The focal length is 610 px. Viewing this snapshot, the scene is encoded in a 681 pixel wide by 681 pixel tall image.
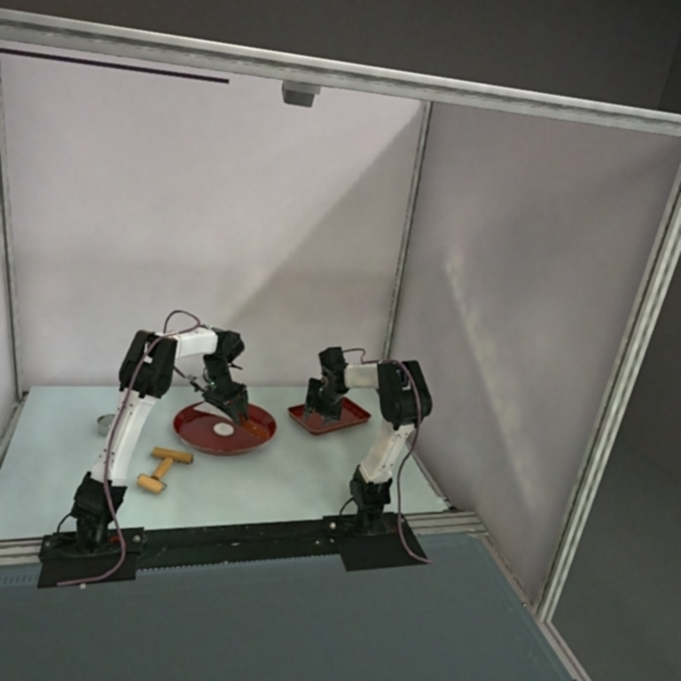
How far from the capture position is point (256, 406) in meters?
1.91

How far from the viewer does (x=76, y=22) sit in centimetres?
65.2

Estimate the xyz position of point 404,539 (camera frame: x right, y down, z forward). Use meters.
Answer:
(0.151, 0.467, 1.422)

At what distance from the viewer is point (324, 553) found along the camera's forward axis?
4.464 ft

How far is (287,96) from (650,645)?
2.40 m

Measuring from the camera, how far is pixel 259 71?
716mm

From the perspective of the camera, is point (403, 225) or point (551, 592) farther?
point (403, 225)

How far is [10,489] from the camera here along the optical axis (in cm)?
143.4

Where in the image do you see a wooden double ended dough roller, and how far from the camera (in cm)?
[165,453], 161.2 cm

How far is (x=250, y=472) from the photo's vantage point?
162.8cm

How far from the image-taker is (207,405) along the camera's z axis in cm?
168.5

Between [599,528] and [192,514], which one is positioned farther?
[599,528]

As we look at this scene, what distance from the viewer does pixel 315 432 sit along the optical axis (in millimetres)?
1834

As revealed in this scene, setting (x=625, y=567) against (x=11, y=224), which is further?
(x=625, y=567)

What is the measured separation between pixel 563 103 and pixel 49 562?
1239 mm

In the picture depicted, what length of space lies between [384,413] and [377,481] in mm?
207

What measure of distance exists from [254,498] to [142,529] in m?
0.29

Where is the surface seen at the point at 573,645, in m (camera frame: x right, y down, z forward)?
(0.855, 1.119, 2.227)
